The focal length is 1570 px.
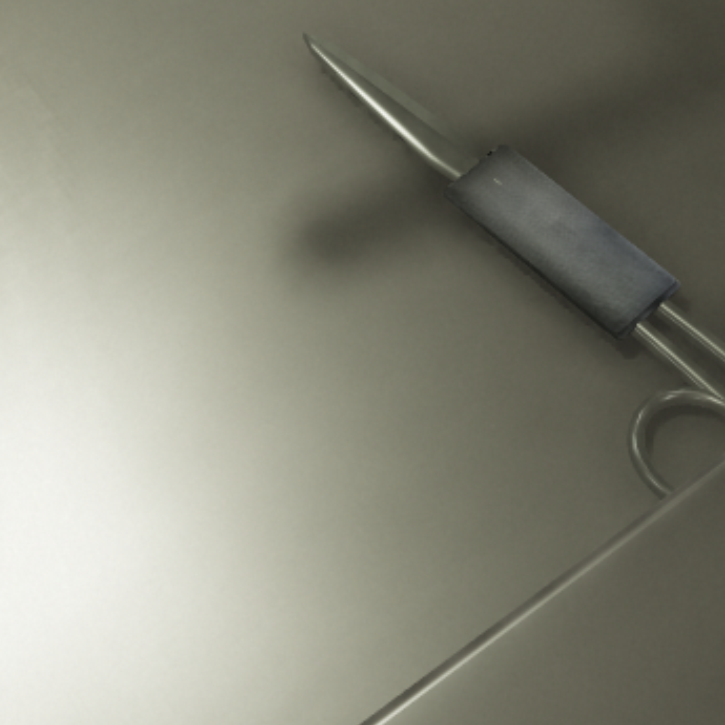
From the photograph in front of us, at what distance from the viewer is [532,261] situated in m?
0.297

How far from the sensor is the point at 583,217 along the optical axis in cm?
30.1

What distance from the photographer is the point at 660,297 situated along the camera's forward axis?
0.950 feet

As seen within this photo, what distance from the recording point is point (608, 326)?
288mm

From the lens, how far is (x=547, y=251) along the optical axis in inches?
11.73

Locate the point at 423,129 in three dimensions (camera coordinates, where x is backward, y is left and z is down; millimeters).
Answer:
(-318, -13, -48)

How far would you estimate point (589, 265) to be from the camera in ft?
0.968

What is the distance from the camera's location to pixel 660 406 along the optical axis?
0.281m

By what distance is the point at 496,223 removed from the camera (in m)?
0.303

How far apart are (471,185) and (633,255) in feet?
0.118

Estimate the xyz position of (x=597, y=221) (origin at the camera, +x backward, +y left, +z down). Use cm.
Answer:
(-30.0, -4.5, -2.7)

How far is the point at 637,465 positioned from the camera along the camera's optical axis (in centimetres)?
27.5

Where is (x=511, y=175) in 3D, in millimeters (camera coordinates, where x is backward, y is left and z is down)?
(-308, -30, -37)
